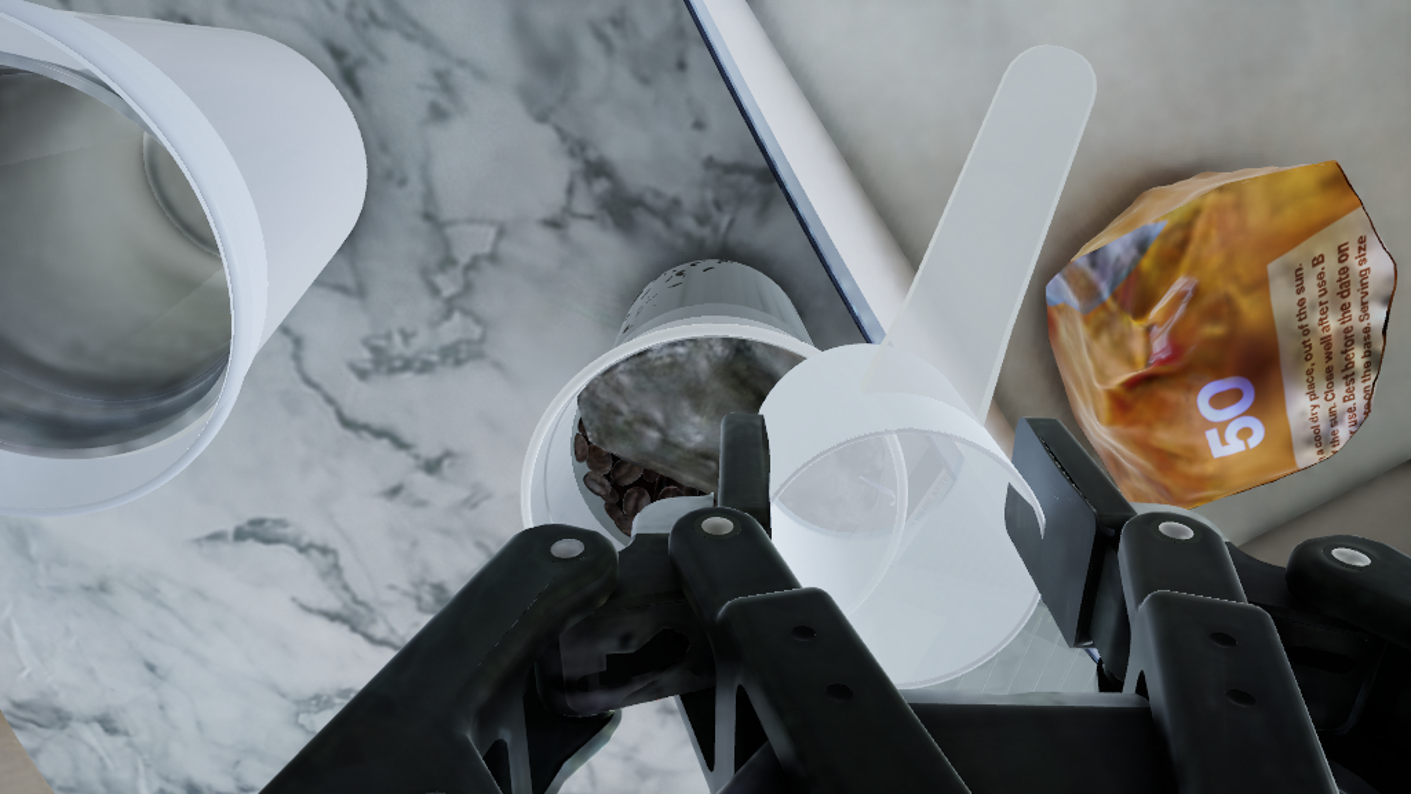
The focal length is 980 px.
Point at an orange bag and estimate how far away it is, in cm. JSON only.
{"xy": [1185, 337], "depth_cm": 28.7}
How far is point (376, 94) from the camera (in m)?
0.33
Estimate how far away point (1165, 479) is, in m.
0.32
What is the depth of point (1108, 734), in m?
0.09
